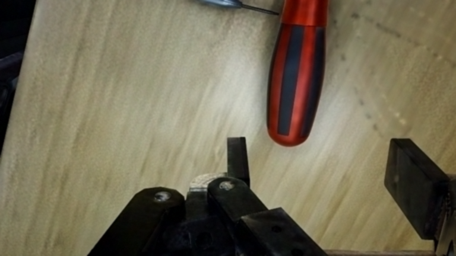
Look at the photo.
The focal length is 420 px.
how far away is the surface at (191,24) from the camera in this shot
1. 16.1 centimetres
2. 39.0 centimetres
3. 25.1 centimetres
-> 3.
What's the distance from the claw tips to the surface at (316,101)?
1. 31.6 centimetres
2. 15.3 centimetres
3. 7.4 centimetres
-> 3.
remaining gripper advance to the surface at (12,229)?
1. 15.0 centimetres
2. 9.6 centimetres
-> 2.
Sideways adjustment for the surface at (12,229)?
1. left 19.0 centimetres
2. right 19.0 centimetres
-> 1.
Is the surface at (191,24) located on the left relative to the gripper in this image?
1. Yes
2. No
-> 1.
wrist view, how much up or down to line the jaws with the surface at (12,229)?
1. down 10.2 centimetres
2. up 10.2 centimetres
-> 1.
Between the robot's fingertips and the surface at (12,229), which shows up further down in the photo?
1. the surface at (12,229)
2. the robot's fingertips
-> 1.
